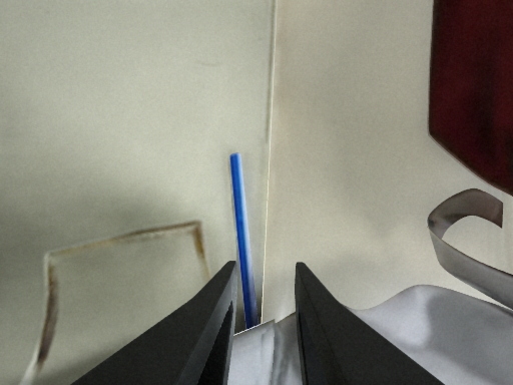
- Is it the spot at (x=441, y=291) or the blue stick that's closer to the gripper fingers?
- the blue stick
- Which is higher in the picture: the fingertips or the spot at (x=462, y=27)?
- the spot at (x=462, y=27)
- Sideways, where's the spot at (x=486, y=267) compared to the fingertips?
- right 93 mm
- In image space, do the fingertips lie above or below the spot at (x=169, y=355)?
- above
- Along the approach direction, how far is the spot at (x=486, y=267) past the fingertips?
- 12 mm
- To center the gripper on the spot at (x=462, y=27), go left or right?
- right
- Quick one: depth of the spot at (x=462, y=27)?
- 181 mm
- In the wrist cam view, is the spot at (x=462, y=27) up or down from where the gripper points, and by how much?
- up 90 mm
